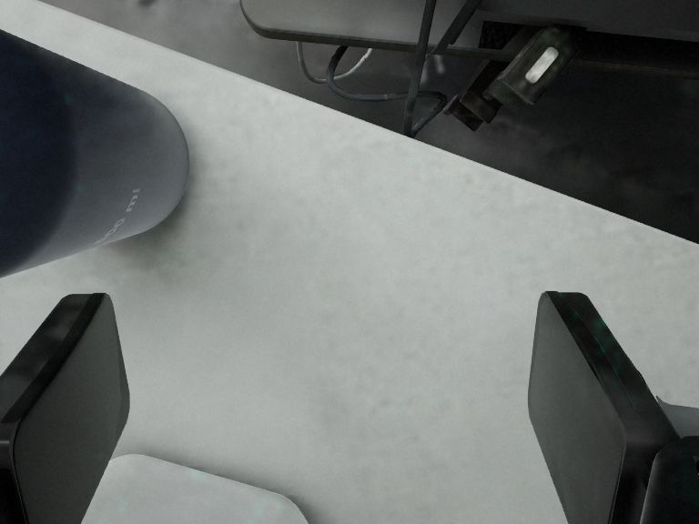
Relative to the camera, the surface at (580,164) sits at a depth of 125 centimetres.
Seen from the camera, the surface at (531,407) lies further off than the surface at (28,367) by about 3 centimetres.
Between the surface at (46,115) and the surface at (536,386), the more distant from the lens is the surface at (46,115).
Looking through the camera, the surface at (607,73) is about 123 centimetres away.
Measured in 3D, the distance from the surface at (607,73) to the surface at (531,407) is 122 centimetres.
